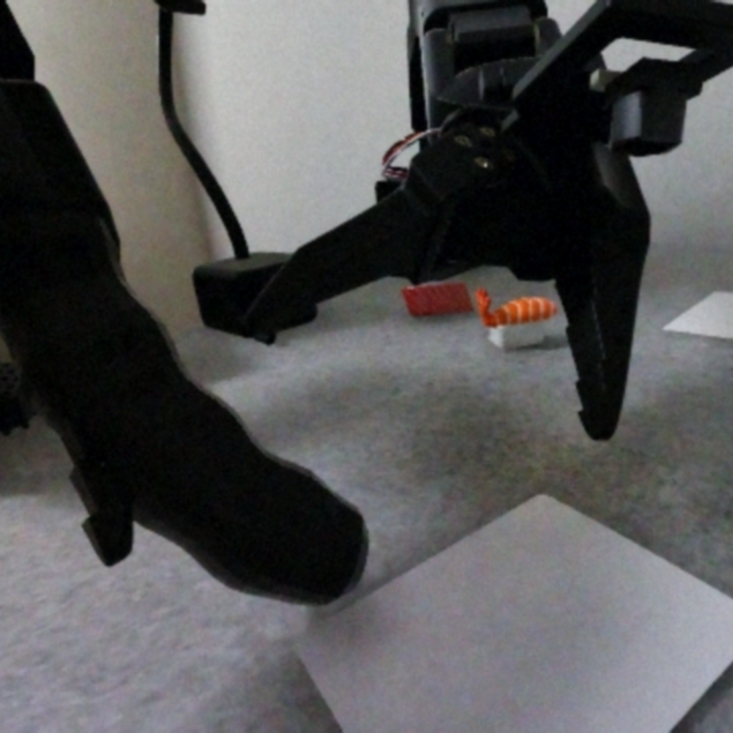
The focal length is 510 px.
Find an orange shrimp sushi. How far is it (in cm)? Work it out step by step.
Position in the image: (524, 318)
Endpoints: (509, 347), (517, 299)
Span in pixels = √((517 - 509)² + (347 - 299)²) = 49 px
Real span ≈ 2.7 cm
Distance = focal length · real span / span in pixels = 510 · 2.7 / 49 = 28.1 cm
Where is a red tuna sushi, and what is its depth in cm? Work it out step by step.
Position in the image: (453, 300)
Endpoints: (405, 302), (470, 296)
Span in pixels = √((470 - 405)² + (302 - 296)²) = 65 px
Real span ≈ 4.4 cm
Distance = focal length · real span / span in pixels = 510 · 4.4 / 65 = 34.5 cm
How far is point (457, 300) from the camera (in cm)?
34.1
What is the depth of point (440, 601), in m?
0.125
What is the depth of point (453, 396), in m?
0.234
